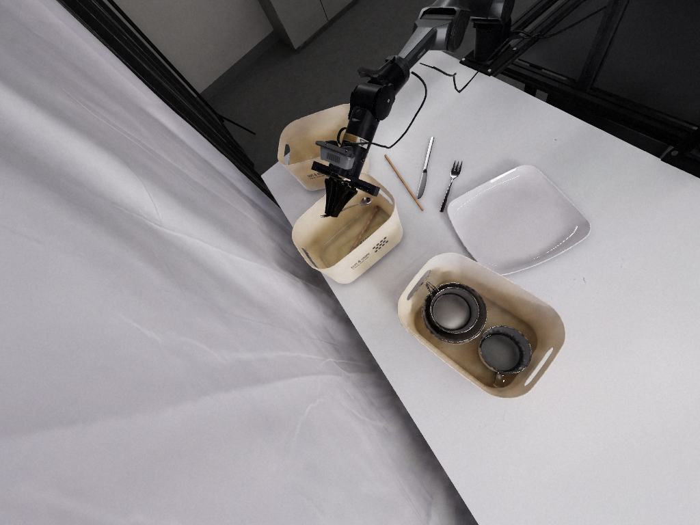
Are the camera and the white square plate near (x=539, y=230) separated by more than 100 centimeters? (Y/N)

N

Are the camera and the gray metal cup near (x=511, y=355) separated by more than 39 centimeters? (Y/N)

Y

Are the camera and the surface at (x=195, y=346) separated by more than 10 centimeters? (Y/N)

Y

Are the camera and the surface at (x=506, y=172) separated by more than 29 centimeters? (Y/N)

Y

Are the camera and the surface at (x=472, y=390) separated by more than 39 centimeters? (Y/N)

Y

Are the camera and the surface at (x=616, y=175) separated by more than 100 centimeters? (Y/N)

N

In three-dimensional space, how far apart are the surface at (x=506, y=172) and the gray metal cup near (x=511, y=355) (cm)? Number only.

42.7

